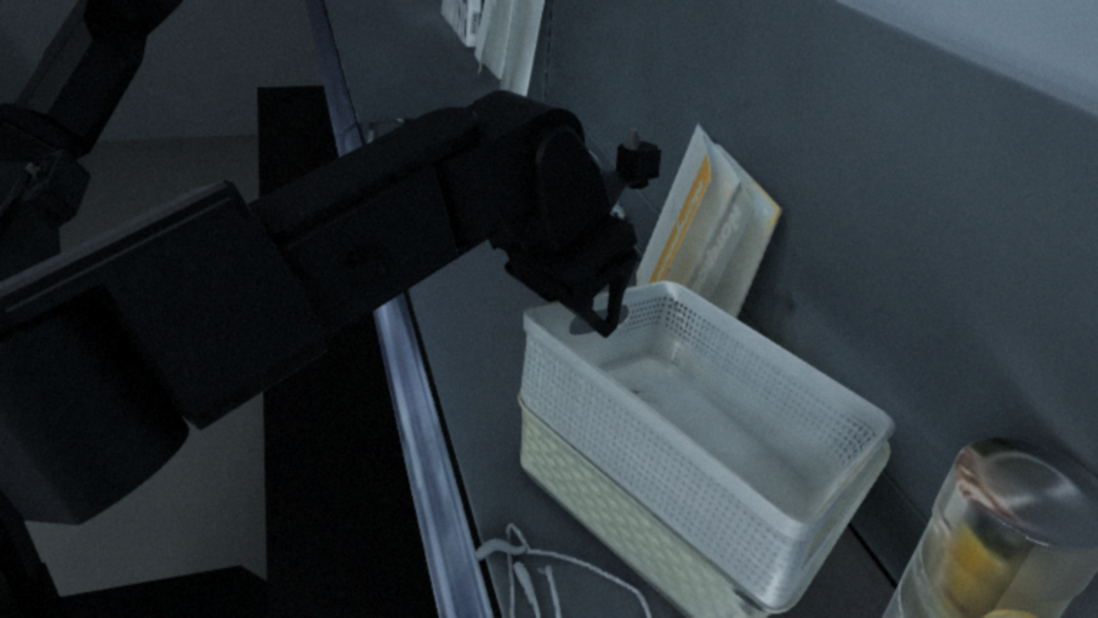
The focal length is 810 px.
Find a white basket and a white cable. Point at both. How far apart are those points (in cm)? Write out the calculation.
White basket: pixel (775, 467), depth ~ 63.3 cm
White cable: pixel (511, 550), depth ~ 60.0 cm
Difference across the image ~ 21.3 cm
Depth difference = 63.3 - 60.0 = 3.3 cm
Distance = sqrt(difference across the image**2 + depth difference**2) = sqrt(21.3**2 + 3.3**2) = 21.6 cm
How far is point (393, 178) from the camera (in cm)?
45.5
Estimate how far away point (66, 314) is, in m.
0.363
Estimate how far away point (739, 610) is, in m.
0.531
